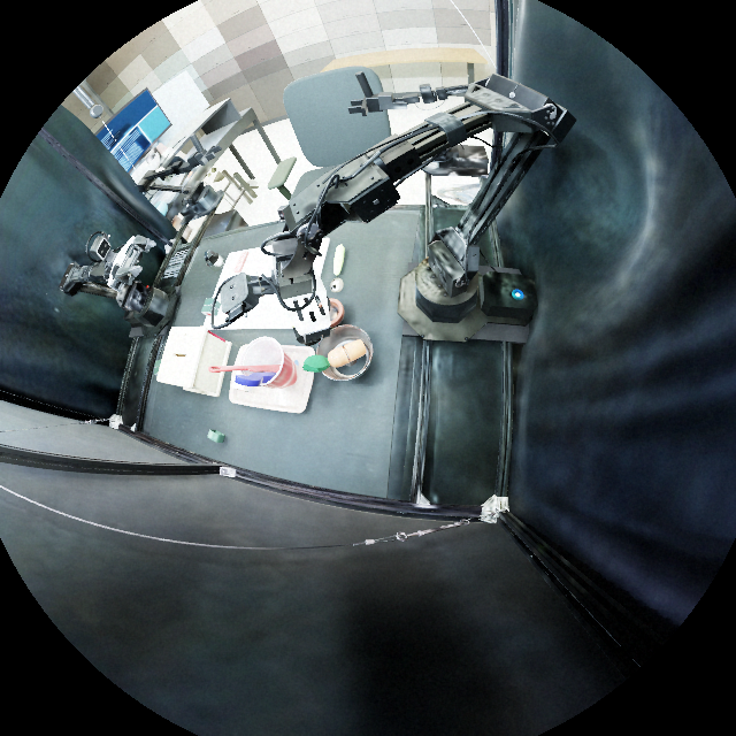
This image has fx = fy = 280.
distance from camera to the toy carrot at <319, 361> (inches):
21.4
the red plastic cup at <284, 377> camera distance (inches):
21.2
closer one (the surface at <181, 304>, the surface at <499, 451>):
surface at <499, 451>
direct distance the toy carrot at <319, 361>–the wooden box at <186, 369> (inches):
13.0
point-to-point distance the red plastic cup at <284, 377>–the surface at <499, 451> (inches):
17.5
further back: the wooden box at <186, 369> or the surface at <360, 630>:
wooden box at <186, 369>
